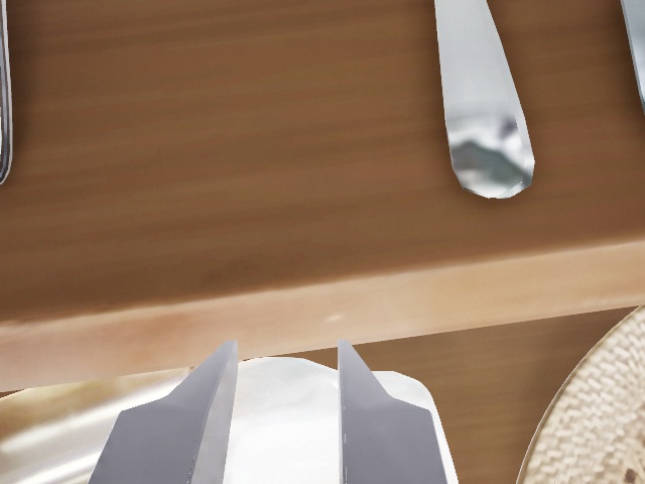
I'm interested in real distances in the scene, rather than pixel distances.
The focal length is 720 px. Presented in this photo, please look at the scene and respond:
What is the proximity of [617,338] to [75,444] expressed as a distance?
1.079 feet

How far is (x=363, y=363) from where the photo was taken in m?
0.119

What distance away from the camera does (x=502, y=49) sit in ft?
0.654

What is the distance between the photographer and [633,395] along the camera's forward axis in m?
0.456

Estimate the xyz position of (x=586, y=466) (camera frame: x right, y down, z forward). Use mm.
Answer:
(160, 136, 438)

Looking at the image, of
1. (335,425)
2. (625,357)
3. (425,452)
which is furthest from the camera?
(625,357)

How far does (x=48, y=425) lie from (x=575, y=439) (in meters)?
0.311

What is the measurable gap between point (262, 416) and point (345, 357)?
265 mm

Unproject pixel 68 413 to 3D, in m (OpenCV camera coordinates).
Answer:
(-0.148, 0.100, 0.420)

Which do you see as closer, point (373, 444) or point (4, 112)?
point (373, 444)

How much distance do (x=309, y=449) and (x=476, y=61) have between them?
23.7 cm

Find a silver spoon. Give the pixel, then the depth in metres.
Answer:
[4,95], 0.198 metres

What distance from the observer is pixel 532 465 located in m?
0.411

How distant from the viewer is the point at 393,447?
92 mm

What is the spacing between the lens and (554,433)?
0.422 m

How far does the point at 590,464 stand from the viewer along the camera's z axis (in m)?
0.440

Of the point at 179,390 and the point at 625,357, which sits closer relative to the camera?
the point at 179,390

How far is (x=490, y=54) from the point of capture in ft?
0.640
